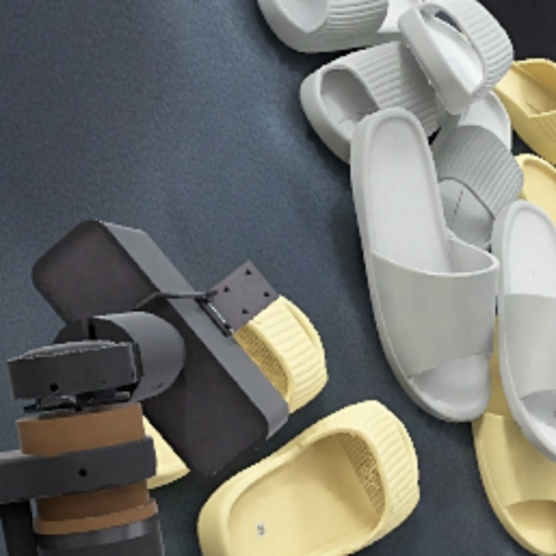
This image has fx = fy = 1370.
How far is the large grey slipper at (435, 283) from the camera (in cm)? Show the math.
Real size ~ 28.1 cm
Edge pixels: (405, 110), (459, 421)
Size in pixels = sqrt((459 - 405)**2 + (421 - 110)**2) = 316 px
Depth = focal length * real size / size in pixels = 1370 * 28.1 / 316 = 121.8 cm
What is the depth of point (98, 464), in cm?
54.5
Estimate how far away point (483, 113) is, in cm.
144.6
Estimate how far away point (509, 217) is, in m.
1.30
